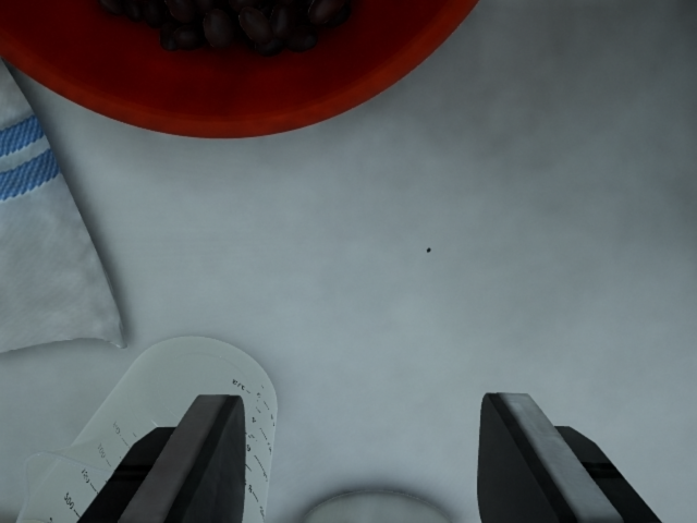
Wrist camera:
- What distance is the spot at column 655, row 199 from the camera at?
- About 23cm
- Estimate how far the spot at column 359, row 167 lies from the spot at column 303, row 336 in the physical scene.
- About 8cm
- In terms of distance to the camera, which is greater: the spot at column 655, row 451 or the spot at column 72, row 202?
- The spot at column 655, row 451
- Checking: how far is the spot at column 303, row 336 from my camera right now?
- About 27cm
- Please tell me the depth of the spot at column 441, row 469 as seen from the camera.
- About 30cm
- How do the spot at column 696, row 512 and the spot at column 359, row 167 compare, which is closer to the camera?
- The spot at column 359, row 167
